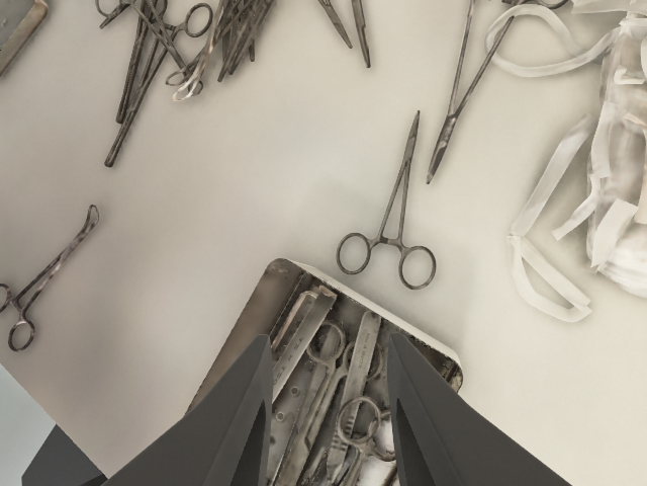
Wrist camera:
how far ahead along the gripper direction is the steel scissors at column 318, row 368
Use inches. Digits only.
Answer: 5.0
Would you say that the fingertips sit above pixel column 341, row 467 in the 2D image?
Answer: yes
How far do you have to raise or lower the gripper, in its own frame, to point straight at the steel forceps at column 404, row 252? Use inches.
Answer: down 3.0
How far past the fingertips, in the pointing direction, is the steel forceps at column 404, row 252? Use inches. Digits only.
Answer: 6.5
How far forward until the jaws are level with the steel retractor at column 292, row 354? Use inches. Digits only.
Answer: 5.1
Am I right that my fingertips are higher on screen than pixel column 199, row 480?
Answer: yes
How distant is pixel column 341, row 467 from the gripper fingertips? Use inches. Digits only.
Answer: 7.9
